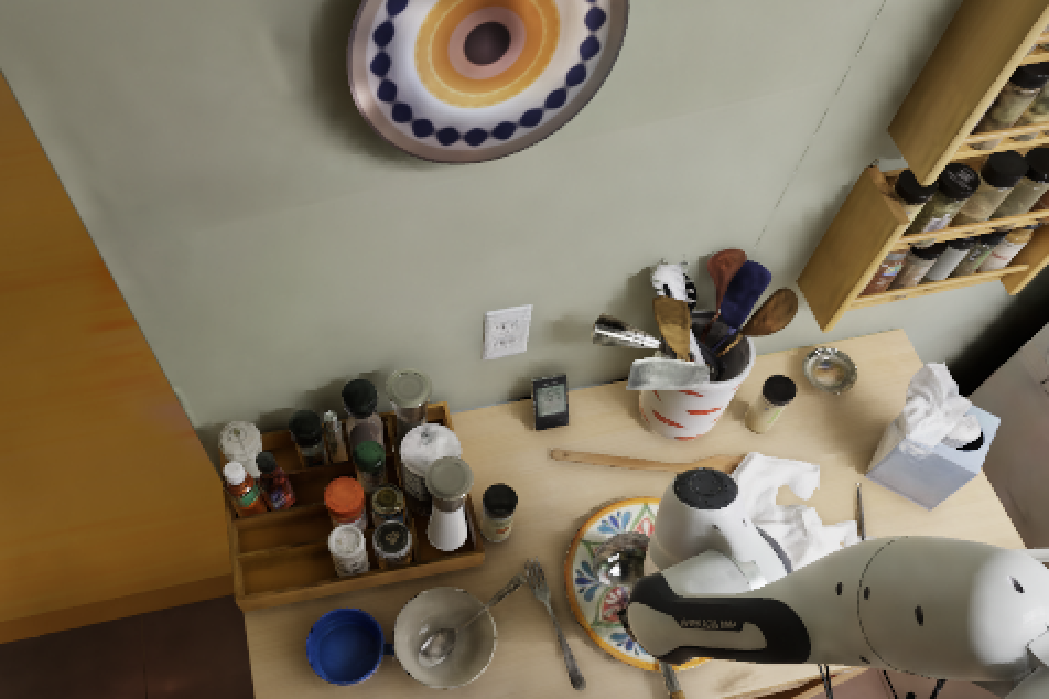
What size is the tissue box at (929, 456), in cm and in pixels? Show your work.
Physical size: about 18.6 cm
Edges: (908, 500), (959, 394)
Apparent size = sqrt((959 - 908)^2 + (500 - 394)^2) = 118 px
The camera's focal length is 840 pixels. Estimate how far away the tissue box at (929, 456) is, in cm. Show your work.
Depth = focal length * physical size / apparent size = 840 * 18.6 / 118 = 132.4 cm
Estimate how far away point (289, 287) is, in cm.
103.2
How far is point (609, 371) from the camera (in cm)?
140.1
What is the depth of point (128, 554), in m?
2.244
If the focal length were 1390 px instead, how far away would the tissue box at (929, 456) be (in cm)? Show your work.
Depth = focal length * physical size / apparent size = 1390 * 18.6 / 118 = 219.1 cm
